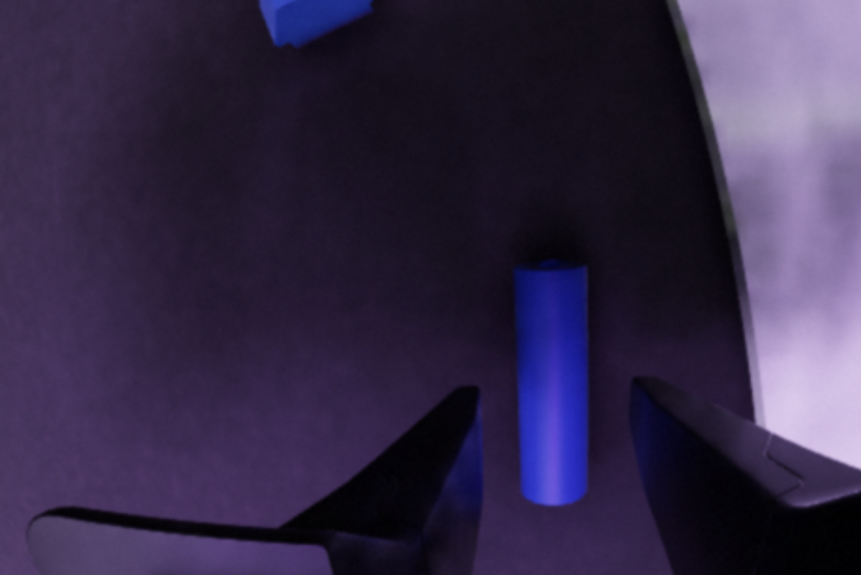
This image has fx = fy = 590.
The maximum extent of the thin blue rod is roughly 0.051 m.
The thin blue rod measures 0.014 m across.
Between the thin blue rod @ (541, 354) and the small blue block @ (309, 2), the distance is 0.078 m.
